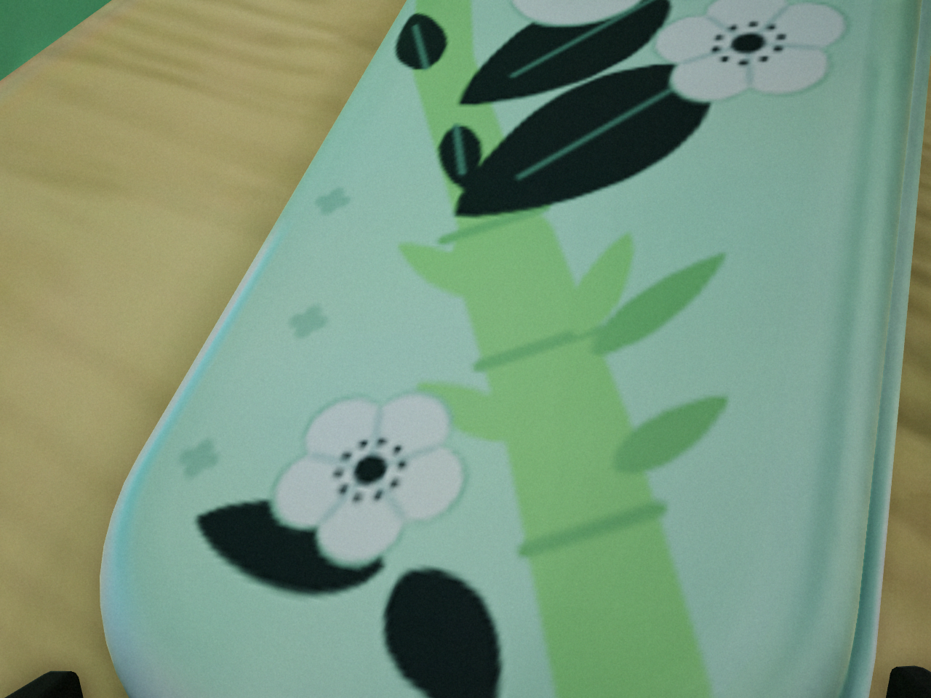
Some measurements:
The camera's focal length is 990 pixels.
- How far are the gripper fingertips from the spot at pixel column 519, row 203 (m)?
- About 0.056 m straight-line.
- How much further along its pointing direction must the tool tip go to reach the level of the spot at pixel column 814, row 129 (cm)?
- Around 2.5 cm forward.
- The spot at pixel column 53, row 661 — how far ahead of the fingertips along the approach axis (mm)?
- Approximately 16 mm.
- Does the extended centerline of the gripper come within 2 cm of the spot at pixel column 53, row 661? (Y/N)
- N
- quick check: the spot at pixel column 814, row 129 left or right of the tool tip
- Right for the spot at pixel column 814, row 129.
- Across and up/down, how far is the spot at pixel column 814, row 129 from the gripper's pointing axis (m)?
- Shift 0.035 m right and 0.058 m up.
